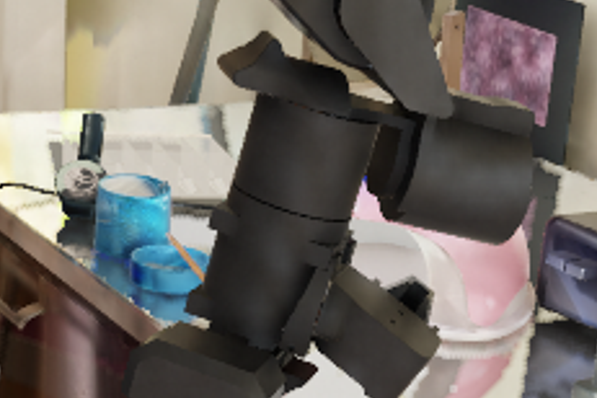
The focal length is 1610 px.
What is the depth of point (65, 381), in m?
1.252
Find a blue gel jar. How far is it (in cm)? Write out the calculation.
Position in the image: (146, 213)
Opposite edges: (96, 215), (169, 215)
Size in the image = 169 − 96 = 73 px
True size ≈ 5.5 cm
Distance from the camera = focal length × true size / size in the image = 1610 × 5.5 / 73 = 121.3 cm
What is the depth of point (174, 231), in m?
1.297
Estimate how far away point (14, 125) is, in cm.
154.2
